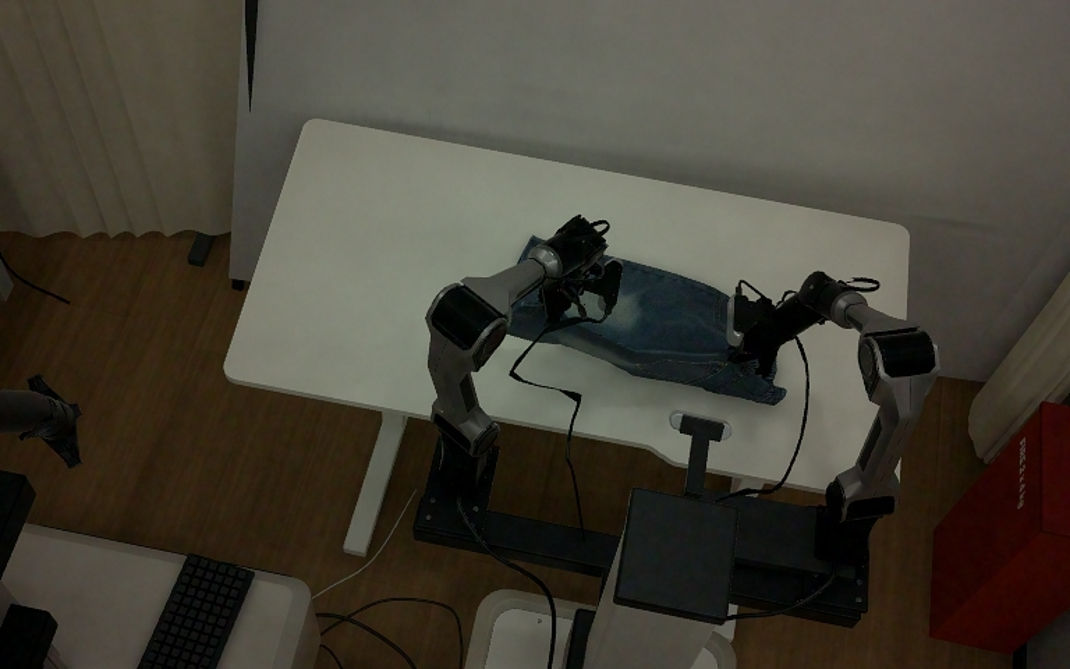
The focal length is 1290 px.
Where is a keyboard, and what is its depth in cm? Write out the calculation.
Location: (202, 601)
Opposite edges: (164, 606), (229, 634)
Span in the image = √((229 − 164)² + (634 − 606)²) = 71 px
True span ≈ 13.3 cm
Distance from the camera = focal length × true span ÷ span in the image = 1290 × 13.3 ÷ 71 = 241.6 cm
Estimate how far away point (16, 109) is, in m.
2.83
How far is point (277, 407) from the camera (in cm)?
306.0
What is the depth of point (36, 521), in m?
2.87
